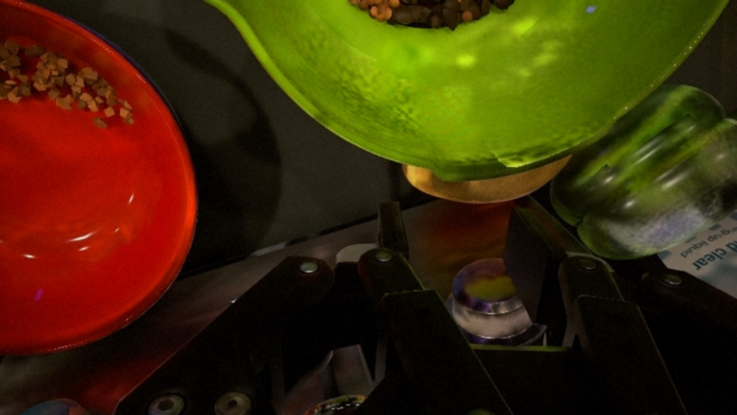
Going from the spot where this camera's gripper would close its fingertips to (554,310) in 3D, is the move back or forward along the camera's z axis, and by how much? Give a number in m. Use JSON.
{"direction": "back", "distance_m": 0.040}

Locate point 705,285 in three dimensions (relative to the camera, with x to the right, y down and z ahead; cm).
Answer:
(7.8, 1.8, 11.6)

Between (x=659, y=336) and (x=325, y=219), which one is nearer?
(x=659, y=336)

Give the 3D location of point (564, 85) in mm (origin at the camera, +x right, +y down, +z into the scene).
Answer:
(83, -52, 212)

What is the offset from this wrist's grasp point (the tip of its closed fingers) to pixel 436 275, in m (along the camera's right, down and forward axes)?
(0.001, 0.022, 0.047)

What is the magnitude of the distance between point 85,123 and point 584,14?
226mm

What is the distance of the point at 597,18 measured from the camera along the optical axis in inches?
8.55

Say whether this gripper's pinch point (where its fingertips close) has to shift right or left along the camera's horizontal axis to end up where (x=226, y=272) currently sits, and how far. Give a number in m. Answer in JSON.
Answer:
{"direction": "left", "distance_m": 0.099}

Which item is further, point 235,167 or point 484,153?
point 235,167

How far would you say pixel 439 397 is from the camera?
0.075m

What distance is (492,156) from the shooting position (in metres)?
0.194

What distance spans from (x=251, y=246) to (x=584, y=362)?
21.1cm

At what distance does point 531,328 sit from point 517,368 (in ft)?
0.311

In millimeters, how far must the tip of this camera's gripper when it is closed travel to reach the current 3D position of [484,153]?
42

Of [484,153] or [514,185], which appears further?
[514,185]

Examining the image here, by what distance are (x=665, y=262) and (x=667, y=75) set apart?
0.129 m

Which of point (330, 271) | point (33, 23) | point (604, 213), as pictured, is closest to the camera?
point (330, 271)

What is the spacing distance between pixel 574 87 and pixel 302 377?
16.4cm

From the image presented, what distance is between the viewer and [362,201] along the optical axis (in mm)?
280

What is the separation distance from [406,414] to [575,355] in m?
0.038

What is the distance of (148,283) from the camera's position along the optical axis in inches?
8.53

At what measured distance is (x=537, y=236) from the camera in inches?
5.59

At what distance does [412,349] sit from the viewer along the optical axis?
8.5 centimetres

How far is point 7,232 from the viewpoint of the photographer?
228 mm

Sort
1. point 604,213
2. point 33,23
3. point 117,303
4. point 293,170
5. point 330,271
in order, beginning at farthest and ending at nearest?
point 293,170 > point 604,213 > point 117,303 > point 33,23 > point 330,271

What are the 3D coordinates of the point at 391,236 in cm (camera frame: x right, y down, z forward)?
(0.6, 0.8, 13.9)

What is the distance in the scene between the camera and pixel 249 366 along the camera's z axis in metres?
0.086
